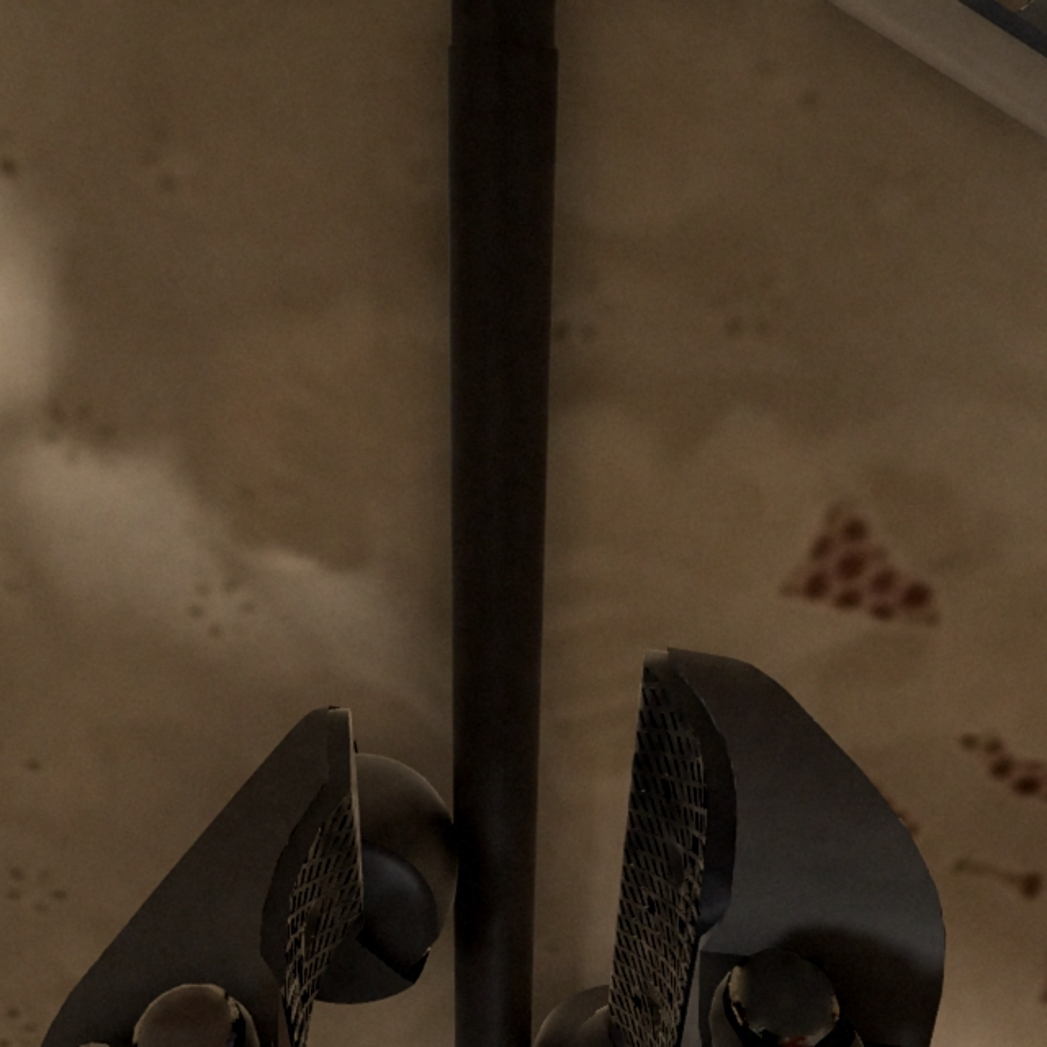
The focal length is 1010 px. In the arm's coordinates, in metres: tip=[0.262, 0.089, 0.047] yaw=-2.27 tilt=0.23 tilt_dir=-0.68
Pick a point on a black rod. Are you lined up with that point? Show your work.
Black rod: at (517, 236)
Spot straight below the gripper: (497, 660)
Error right in the image ~ 0.002 m
Error up in the image ~ 0.059 m
Image right, in the arm's axes = (cos(yaw), sin(yaw)) = (cos(-2.27), sin(-2.27)) = (-0.644, -0.765)
Image up, in the arm's axes = (-sin(yaw), cos(yaw)) = (0.765, -0.644)
Move = error right * image right + error up * image up = 0.002 * (-0.644, -0.765) + 0.059 * (0.765, -0.644) = (0.044, -0.040) m
New position = tip + move = (0.262, 0.089) + (0.044, -0.040) = (0.306, 0.049) m
Length of the move = sqrt(0.044**2 + (-0.040)**2) = 0.059 m
Lined up (within 0.02 m)? 0.059 >= 0.02, so no
